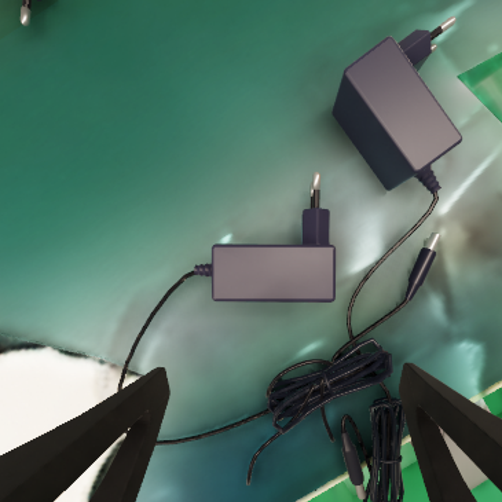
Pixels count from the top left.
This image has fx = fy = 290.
* **the black power adapter seen at x=268, y=273 lateral displacement from the jaws:** 0.8 cm left.
* **fingertips to the black power adapter seen at x=268, y=273 along approach axis:** 4.1 cm.
* **point x=318, y=14 left/right from fingers:** 1.8 cm right.
